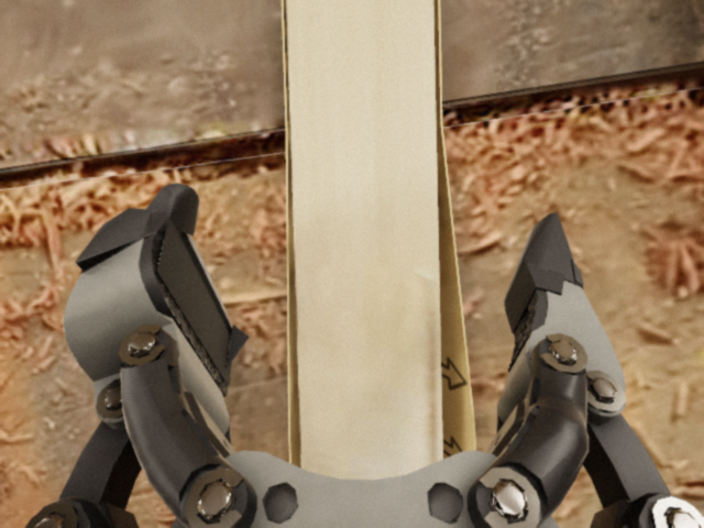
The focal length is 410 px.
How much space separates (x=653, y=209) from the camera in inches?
6.62

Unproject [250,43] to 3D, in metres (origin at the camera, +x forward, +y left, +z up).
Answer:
(0.167, 0.042, 0.090)

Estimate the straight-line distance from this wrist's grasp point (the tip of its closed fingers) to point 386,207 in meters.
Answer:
0.015

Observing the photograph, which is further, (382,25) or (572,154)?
(572,154)

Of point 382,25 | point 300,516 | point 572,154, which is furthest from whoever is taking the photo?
point 572,154

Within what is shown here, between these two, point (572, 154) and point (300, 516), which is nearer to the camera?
point (300, 516)

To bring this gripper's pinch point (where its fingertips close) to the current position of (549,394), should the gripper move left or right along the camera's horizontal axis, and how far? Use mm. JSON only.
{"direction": "right", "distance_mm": 31}

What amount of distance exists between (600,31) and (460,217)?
0.293 feet

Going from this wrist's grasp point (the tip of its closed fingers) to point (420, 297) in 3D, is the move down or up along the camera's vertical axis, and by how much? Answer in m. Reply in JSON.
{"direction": "down", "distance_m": 0.026}

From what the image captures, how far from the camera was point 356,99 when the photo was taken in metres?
0.140

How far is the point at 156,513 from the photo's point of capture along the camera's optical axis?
18.8 centimetres

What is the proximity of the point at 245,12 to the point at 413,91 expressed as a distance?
8.1cm

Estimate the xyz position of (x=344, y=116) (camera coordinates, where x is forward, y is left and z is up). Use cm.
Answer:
(14.1, 0.2, 5.1)

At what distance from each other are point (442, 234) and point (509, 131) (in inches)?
2.14

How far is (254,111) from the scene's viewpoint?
0.170m

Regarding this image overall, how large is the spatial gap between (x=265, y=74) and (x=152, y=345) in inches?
5.15

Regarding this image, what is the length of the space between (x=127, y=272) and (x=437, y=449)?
0.407ft

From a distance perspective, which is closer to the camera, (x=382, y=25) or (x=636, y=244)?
(x=382, y=25)

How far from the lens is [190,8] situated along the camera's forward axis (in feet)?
0.545

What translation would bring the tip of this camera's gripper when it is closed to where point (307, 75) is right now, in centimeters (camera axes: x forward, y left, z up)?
(0.8, 2.0, 5.1)

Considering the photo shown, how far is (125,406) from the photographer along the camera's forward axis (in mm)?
69

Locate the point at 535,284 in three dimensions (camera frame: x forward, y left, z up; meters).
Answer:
(0.102, -0.046, -0.005)

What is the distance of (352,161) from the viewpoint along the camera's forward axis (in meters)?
0.142

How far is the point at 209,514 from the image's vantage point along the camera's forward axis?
0.058 m

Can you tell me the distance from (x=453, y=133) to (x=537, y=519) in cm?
14.4

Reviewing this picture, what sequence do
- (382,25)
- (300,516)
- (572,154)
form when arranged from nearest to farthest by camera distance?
(300,516) < (382,25) < (572,154)

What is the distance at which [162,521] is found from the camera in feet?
0.616
